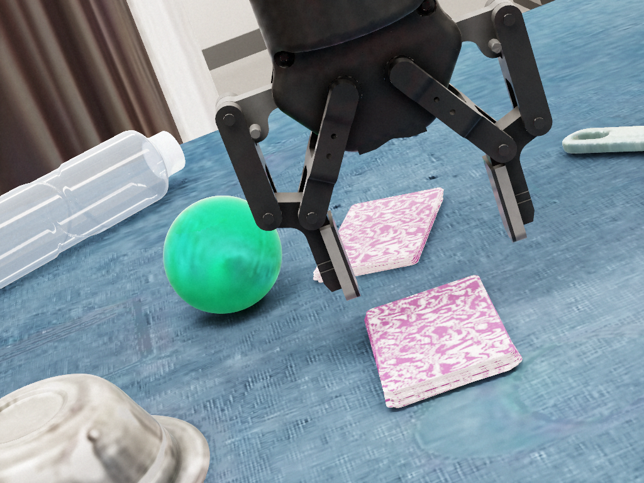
lens-to-pixel (374, 291) distance	68 centimetres
the clear plastic bottle at (116, 188) camera distance	91 centimetres
farther from viewpoint the green ball at (221, 277) vs the pink cards at (466, 329)	the green ball
depth to the light green hand brush at (596, 144)	74 centimetres
camera depth of pixel (144, 233)	89 centimetres
